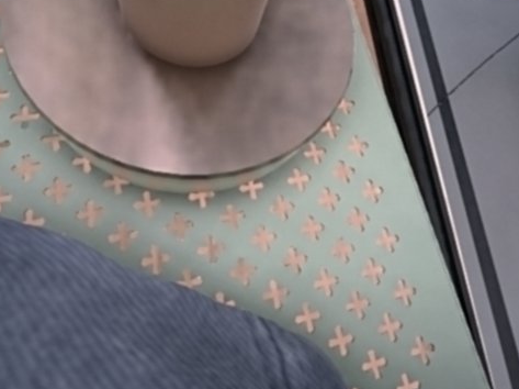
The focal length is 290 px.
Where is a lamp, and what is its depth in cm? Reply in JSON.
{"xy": [227, 26], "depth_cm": 6.6}
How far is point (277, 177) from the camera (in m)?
0.093
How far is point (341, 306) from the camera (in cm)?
8.5
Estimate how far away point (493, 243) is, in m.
1.227
